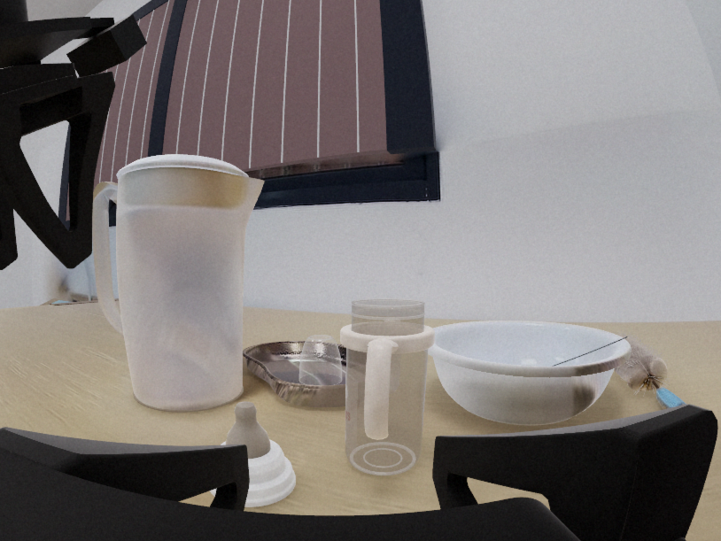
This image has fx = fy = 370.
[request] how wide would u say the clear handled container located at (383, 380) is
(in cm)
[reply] 4.7 centimetres
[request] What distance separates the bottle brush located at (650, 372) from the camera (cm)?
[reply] 25.3 centimetres
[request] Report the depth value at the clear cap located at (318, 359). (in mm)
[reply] 360 millimetres
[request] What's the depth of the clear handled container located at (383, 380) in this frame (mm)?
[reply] 164 millimetres
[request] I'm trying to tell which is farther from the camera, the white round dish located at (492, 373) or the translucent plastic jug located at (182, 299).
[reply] the translucent plastic jug
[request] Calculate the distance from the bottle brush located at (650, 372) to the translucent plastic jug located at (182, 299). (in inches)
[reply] 17.0 inches
